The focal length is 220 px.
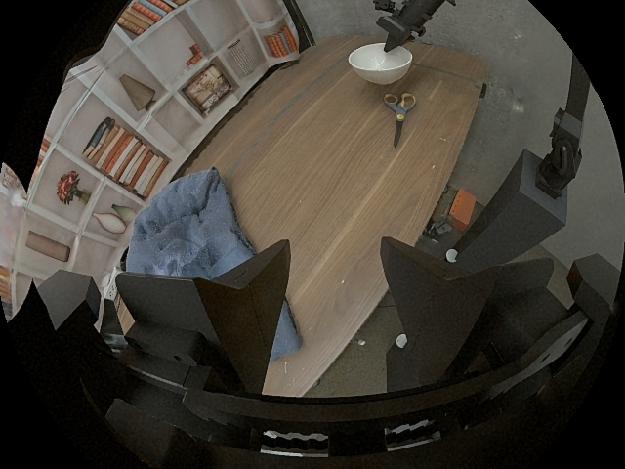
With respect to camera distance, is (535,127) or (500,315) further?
(535,127)

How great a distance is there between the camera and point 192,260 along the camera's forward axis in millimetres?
326

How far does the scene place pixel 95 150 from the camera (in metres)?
0.346

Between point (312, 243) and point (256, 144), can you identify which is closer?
point (312, 243)

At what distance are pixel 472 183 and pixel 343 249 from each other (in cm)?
112.4

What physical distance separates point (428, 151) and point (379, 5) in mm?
334

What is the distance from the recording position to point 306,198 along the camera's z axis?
42.6 cm

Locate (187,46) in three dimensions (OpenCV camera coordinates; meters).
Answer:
(-0.359, -0.538, 0.388)

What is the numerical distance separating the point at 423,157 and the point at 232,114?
2.094 ft

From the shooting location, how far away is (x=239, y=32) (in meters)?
0.487

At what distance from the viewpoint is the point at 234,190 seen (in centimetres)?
50.3

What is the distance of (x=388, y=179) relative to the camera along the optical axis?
0.385 m

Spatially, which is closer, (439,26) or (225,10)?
(225,10)

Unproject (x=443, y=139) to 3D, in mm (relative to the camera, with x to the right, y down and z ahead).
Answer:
(278, -201, 376)

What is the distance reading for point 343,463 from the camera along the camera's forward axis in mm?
11

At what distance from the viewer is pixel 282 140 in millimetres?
515

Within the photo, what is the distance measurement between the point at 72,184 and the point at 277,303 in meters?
0.693
